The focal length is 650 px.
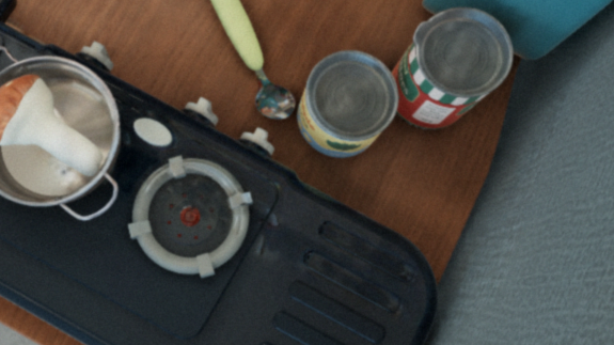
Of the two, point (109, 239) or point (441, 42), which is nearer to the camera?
point (109, 239)

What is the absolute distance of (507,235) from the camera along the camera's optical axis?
42.9 centimetres

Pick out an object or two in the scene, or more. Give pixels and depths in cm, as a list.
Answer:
- tomato can (455, 55): 45.9 cm
- dark toy stove (234, 268): 43.7 cm
- spoon (247, 44): 50.9 cm

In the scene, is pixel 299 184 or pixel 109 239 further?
pixel 299 184

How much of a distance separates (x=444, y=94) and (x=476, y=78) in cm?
2.7

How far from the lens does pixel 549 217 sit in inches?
15.00

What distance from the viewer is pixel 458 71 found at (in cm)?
45.6

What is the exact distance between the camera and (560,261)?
1.113 feet

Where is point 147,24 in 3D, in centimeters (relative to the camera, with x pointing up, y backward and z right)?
(12.1, -51.7, -13.0)

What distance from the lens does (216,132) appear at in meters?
0.462

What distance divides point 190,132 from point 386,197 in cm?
16.0

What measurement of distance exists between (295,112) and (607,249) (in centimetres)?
27.0

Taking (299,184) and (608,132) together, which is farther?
(299,184)

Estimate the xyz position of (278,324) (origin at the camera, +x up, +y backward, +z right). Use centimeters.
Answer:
(-10.2, -43.4, -2.0)

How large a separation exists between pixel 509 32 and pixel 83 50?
1.040ft

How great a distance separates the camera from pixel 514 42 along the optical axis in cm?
50.5

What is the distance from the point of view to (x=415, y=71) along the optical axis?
0.456 meters

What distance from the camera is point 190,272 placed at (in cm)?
42.8
